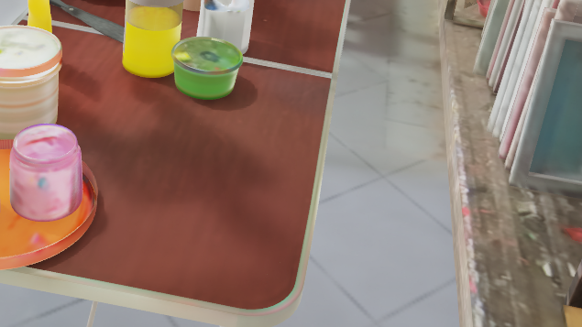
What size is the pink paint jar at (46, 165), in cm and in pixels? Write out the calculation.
Physical size ≈ 12.7 cm
Edges: (46, 123), (46, 221)
Apparent size = 221 - 123 = 98 px
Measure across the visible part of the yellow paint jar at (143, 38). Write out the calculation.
Physical size ≈ 9.3 cm
Edges: (123, 37), (179, 40)
Apparent size = sqrt((179 - 123)^2 + (40 - 37)^2) = 56 px
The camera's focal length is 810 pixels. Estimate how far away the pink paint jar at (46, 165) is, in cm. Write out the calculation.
Distance from the camera = focal length * physical size / apparent size = 810 * 12.7 / 98 = 105.0 cm
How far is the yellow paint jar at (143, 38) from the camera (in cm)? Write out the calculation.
Distance from the camera = focal length * physical size / apparent size = 810 * 9.3 / 56 = 134.5 cm
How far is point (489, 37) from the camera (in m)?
2.73
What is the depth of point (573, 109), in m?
2.21
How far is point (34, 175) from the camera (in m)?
1.01
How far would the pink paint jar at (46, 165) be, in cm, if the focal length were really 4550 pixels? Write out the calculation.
Distance from the camera = focal length * physical size / apparent size = 4550 * 12.7 / 98 = 589.6 cm
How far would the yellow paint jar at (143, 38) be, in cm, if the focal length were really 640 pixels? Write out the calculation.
Distance from the camera = focal length * physical size / apparent size = 640 * 9.3 / 56 = 106.3 cm
